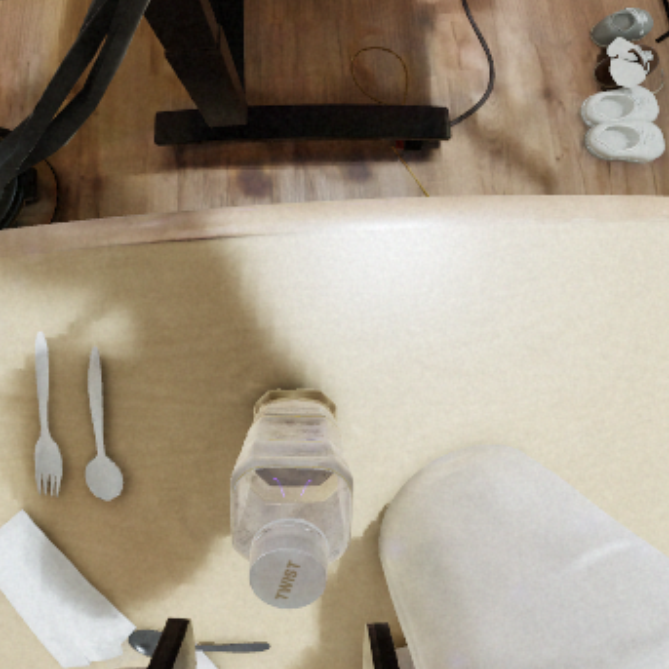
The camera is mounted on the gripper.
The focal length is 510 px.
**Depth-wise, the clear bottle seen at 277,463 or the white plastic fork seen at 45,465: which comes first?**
the clear bottle

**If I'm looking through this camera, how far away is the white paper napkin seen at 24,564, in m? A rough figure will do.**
about 0.39 m

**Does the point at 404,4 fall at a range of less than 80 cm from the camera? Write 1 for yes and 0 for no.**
0

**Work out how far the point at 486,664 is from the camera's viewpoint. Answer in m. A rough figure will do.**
about 0.19 m

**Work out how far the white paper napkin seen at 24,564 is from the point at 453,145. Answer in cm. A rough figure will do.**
about 115 cm

